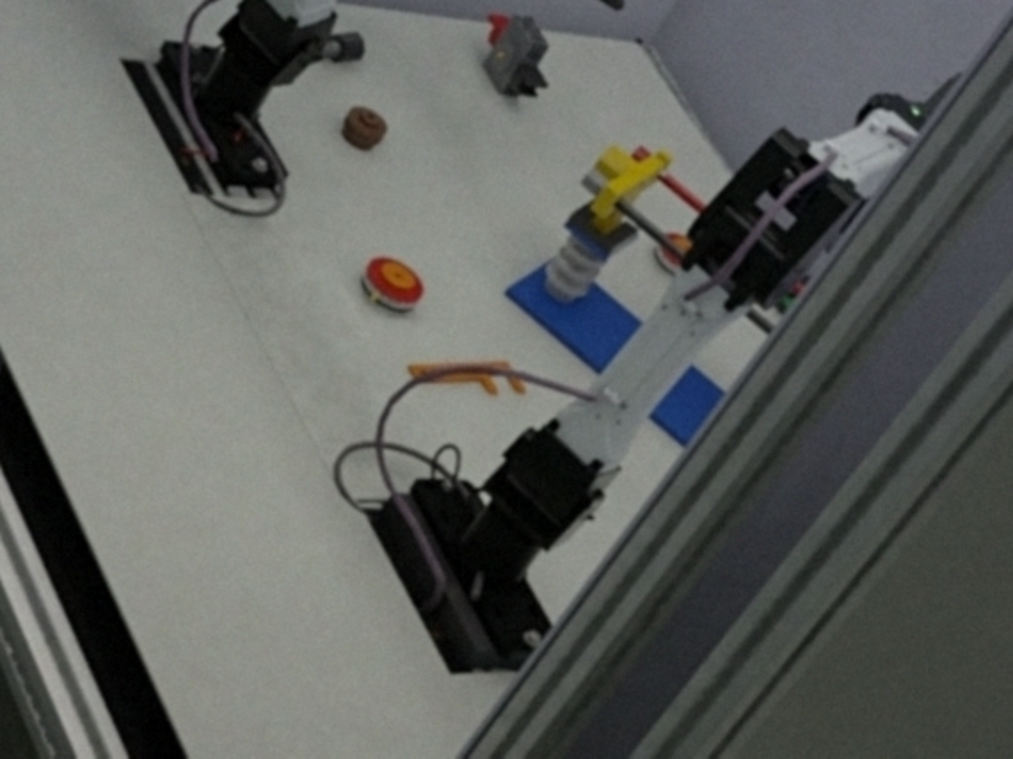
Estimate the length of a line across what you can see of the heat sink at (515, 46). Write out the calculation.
Real size ≈ 9.4 cm
Endpoints: (515, 14), (515, 97)
Apparent size = 97 - 14 = 83 px
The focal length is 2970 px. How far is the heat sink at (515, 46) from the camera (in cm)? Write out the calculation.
Distance from the camera = focal length * real size / apparent size = 2970 * 9.4 / 83 = 336.4 cm
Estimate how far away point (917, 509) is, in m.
1.836
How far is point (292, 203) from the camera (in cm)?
293.4
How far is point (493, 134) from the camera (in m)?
3.242
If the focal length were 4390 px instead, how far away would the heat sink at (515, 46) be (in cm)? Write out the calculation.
Distance from the camera = focal length * real size / apparent size = 4390 * 9.4 / 83 = 497.2 cm
